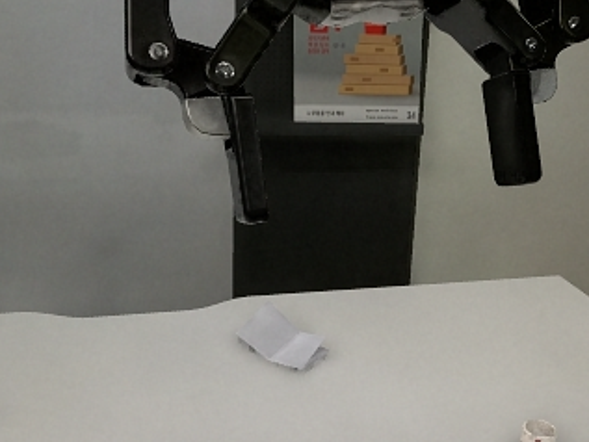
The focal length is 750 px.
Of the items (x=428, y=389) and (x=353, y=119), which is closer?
(x=428, y=389)

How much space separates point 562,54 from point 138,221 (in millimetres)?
780

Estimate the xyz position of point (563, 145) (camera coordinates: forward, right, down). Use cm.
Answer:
(132.3, 49.6, -13.8)

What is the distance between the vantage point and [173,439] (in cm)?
67.7

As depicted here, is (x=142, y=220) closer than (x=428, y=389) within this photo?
No

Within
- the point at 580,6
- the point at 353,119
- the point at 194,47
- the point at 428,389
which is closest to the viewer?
the point at 194,47

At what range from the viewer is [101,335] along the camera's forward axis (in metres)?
0.863

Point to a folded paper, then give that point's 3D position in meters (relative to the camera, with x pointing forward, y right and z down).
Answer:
(274,340), at (0.826, -0.021, 0.130)

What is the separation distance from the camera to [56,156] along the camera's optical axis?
1.182 m

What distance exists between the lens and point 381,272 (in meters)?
1.328

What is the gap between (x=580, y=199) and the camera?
136.3cm

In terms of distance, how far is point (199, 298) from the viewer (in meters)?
1.289

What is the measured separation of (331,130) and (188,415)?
59.1 cm

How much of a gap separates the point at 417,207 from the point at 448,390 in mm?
598

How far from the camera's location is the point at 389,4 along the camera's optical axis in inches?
8.95

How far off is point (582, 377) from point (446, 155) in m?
0.590

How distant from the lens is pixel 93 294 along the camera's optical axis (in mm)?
1257

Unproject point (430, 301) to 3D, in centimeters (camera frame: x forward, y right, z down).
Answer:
(96.0, 17.7, 10.5)
